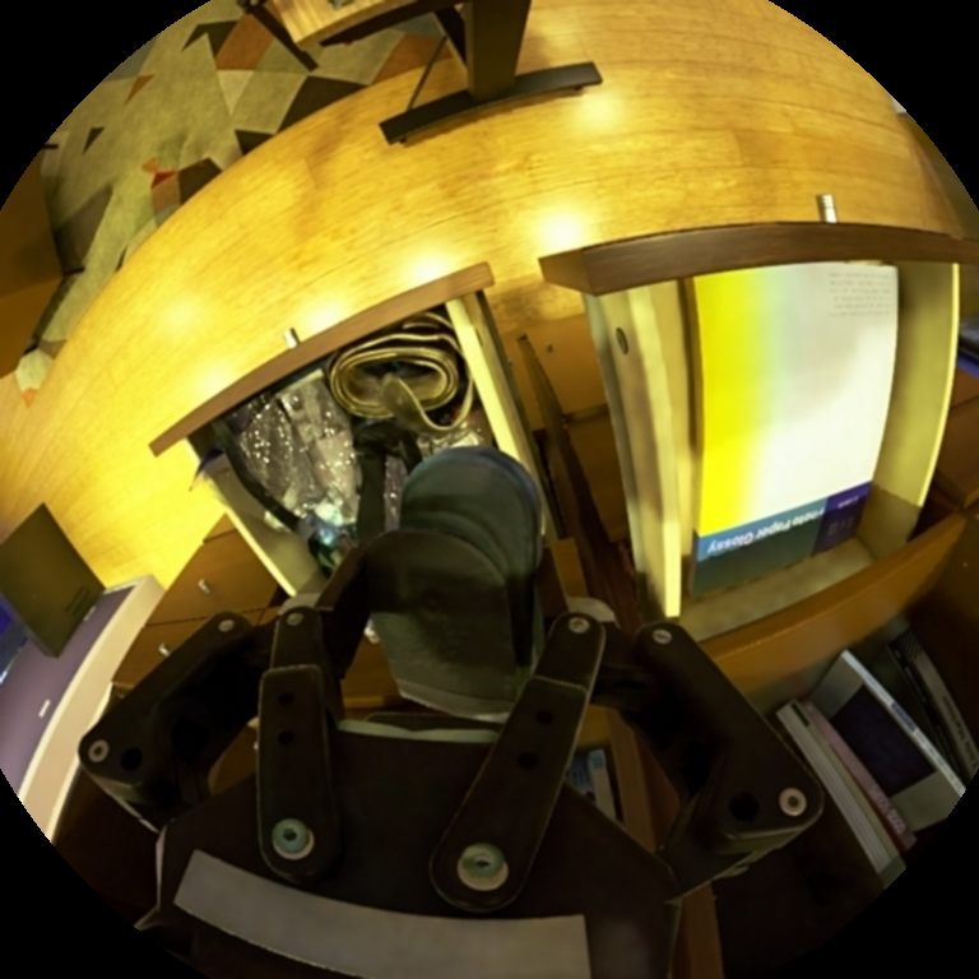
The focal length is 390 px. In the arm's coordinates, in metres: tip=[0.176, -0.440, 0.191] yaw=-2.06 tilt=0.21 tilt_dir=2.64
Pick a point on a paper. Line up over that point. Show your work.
Paper: pixel (764, 343)
Going straight down, the gripper lands at: (472, 396)
Error right in the image ~ 0.195 m
Error up in the image ~ 0.069 m
Image right, in the arm's axes = (cos(yaw), sin(yaw)) = (cos(-2.06), sin(-2.06)) = (-0.470, -0.883)
Image up, in the arm's axes = (-sin(yaw), cos(yaw)) = (0.883, -0.470)
Move = error right * image right + error up * image up = 0.195 * (-0.470, -0.883) + 0.069 * (0.883, -0.470) = (-0.031, -0.205) m
Goal = tip + move = (0.176, -0.440) + (-0.031, -0.205) = (0.145, -0.645) m
Distance to move = sqrt((-0.031)**2 + (-0.205)**2) = 0.207 m
Lined up before the move (within 0.02 m)? 0.207 >= 0.02, so no
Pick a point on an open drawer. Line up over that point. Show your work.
Open drawer: pixel (464, 309)
Going straight down, the gripper lands at: (472, 396)
Error right in the image ~ -0.003 m
Error up in the image ~ 0.066 m
Image right, in the arm's axes = (cos(yaw), sin(yaw)) = (cos(-2.06), sin(-2.06)) = (-0.470, -0.883)
Image up, in the arm's axes = (-sin(yaw), cos(yaw)) = (0.883, -0.470)
Move = error right * image right + error up * image up = -0.003 * (-0.470, -0.883) + 0.066 * (0.883, -0.470) = (0.060, -0.028) m
Goal = tip + move = (0.176, -0.440) + (0.060, -0.028) = (0.236, -0.468) m
Distance to move = sqrt(0.060**2 + (-0.028)**2) = 0.066 m
Lined up before the move (within 0.02 m)? 0.066 >= 0.02, so no
